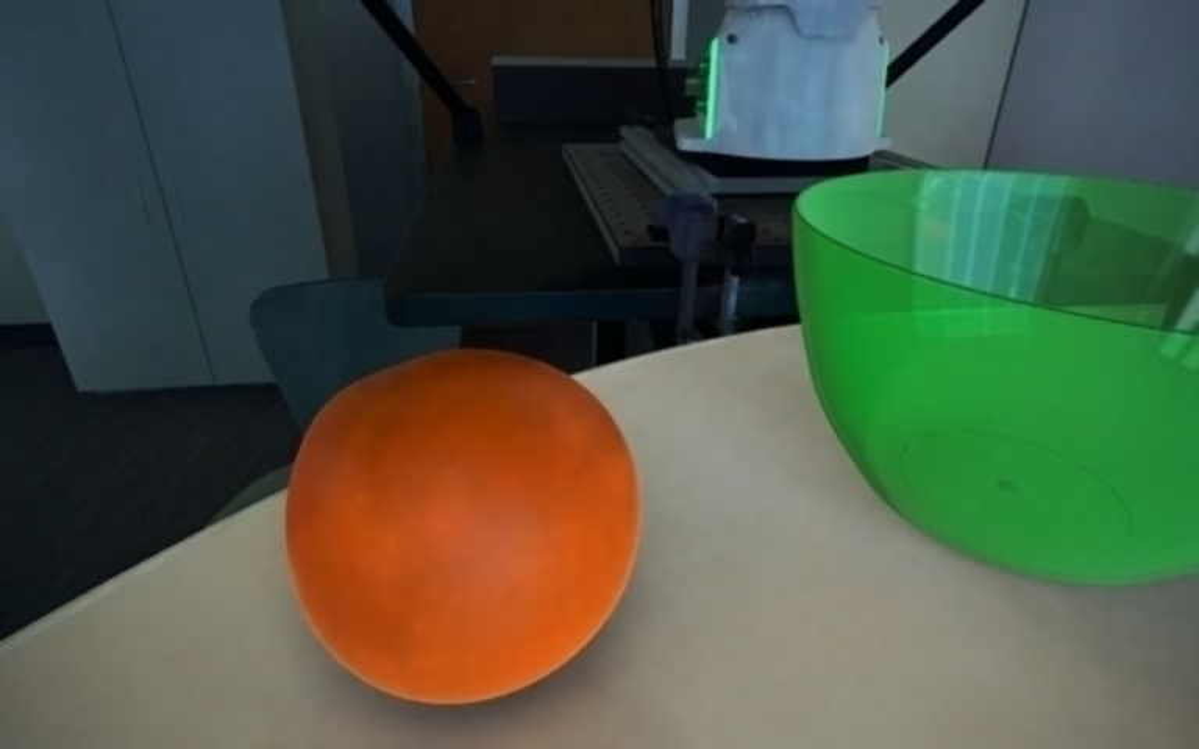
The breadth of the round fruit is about 6.5 centimeters.
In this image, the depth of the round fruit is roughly 11.1 centimeters.
